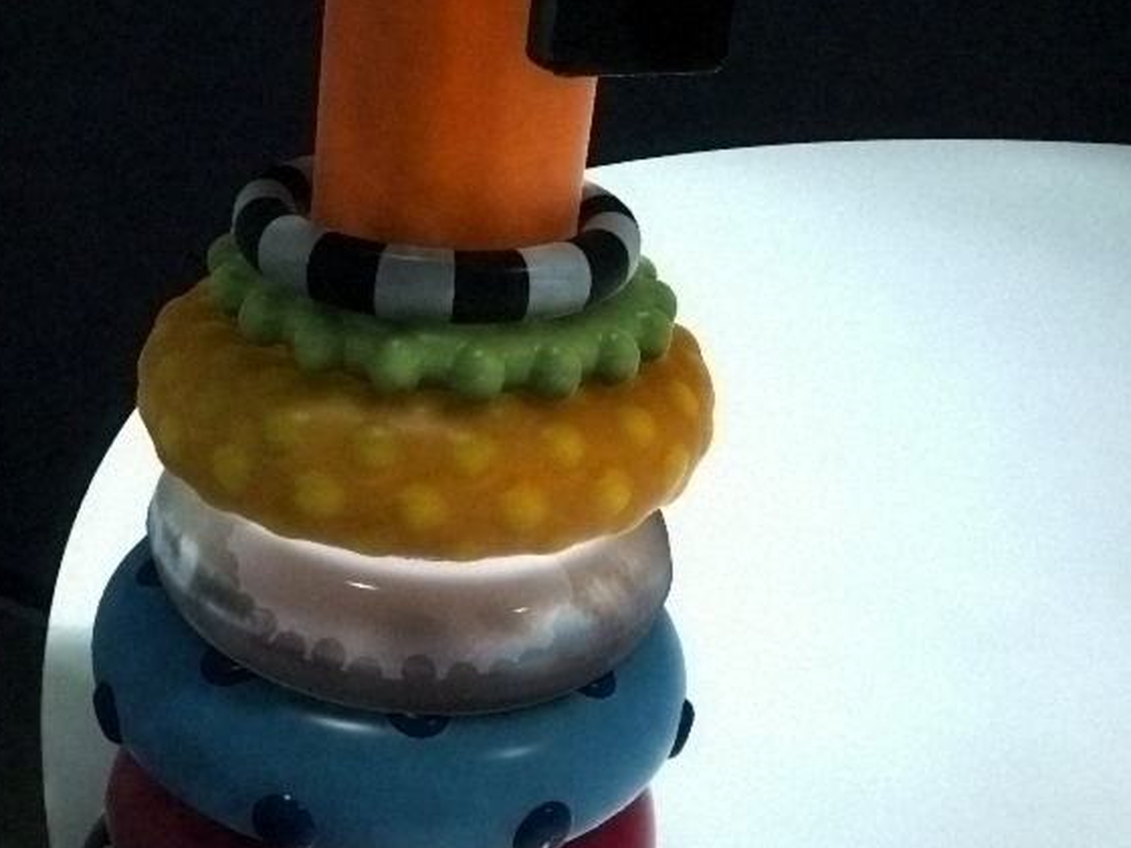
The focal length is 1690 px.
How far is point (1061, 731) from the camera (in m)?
0.38
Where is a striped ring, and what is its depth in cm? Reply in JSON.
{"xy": [562, 287], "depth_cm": 22.4}
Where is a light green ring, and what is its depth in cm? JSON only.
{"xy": [380, 348], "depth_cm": 22.0}
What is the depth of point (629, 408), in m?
0.23
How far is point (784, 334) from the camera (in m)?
0.59
